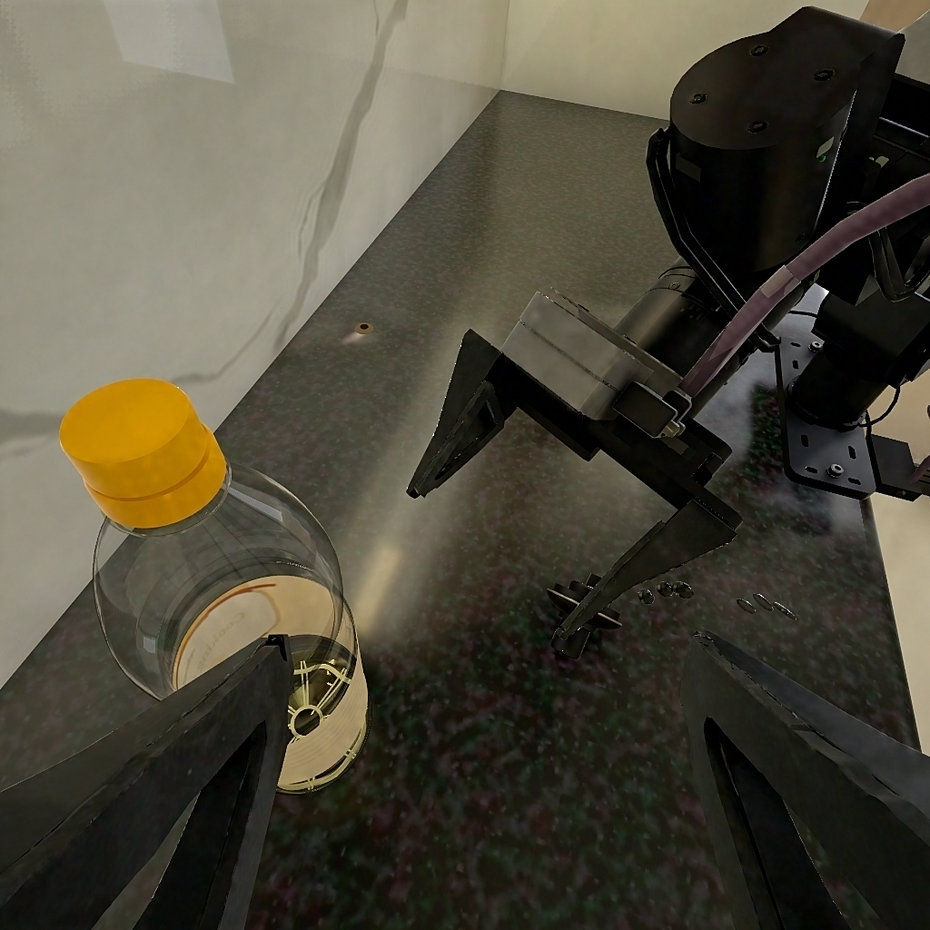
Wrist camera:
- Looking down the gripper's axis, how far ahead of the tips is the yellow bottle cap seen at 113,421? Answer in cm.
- 4.5 centimetres
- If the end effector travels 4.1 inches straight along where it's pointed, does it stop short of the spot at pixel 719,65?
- yes
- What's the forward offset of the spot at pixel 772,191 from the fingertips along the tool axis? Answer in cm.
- 13.9 centimetres
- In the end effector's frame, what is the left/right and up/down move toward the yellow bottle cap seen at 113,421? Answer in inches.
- left: 3.4 inches, up: 1.1 inches
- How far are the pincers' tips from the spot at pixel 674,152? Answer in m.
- 0.195 metres
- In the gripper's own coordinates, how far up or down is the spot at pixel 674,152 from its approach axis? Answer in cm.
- up: 9.1 centimetres
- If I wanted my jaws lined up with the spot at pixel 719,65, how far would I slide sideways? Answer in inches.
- right: 3.3 inches
